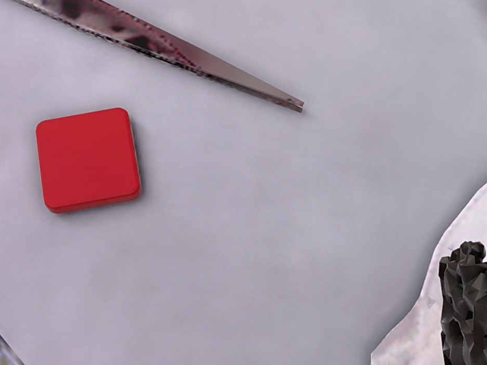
Prompt: Sideways, where's the metal tweezers at (153,43) compared to the fingertips?
Response: Left 1.1 centimeters.

Prompt: What horizontal-and-vertical displacement aligns the gripper with the red square block at (97,154)?
Response: Left 2.5 centimeters, up 0.2 centimeters.

Prompt: Could you work out how far sideways the hand has to go to line up with the spot at pixel (312,238)?
Response: Right 3.1 centimeters.

